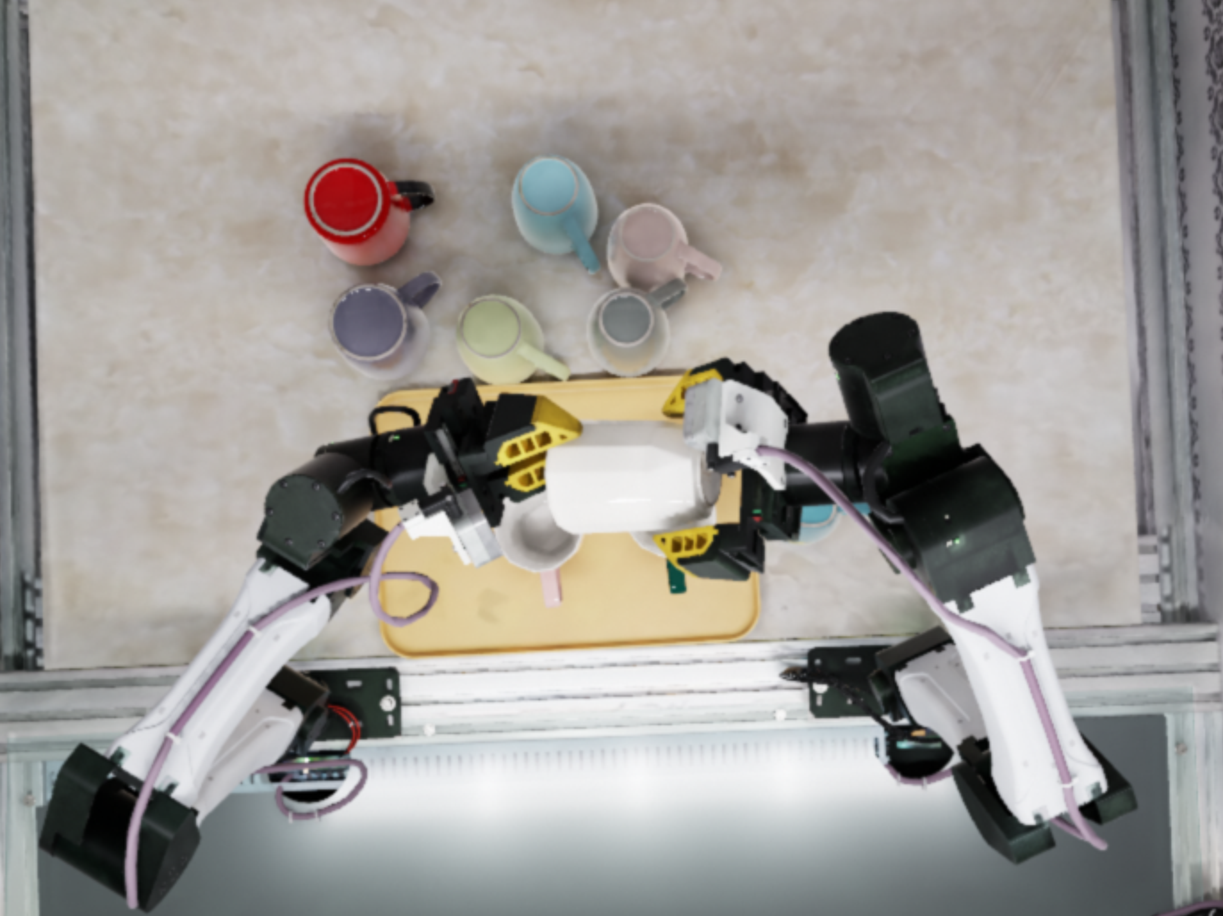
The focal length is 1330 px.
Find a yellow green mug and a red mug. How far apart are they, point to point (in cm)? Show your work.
Yellow green mug: at (484, 330), depth ≈ 123.9 cm
Red mug: at (375, 207), depth ≈ 125.8 cm
Offset across the image ≈ 15.9 cm
Depth offset = 125.8 - 123.9 = 1.9 cm
Straight-line distance = √(offset across the image² + depth offset²) = √(15.9² + 1.9²) = 16.0 cm
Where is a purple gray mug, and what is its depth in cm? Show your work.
Position in the image: (380, 332)
Edge pixels: (331, 340), (427, 322)
Span in pixels = √((427 - 331)² + (340 - 322)²) = 98 px
Real span ≈ 9.9 cm
Distance from the camera = focal length · real span / span in pixels = 1330 · 9.9 / 98 = 134.4 cm
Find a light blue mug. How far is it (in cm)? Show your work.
Position in the image: (549, 191)
Edge pixels: (515, 217), (597, 212)
Span in pixels = √((597 - 515)² + (217 - 212)²) = 82 px
Real span ≈ 8.1 cm
Distance from the camera = focal length · real span / span in pixels = 1330 · 8.1 / 82 = 131.4 cm
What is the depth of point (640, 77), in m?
1.349
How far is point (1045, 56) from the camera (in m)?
1.354
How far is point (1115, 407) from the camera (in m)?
1.345
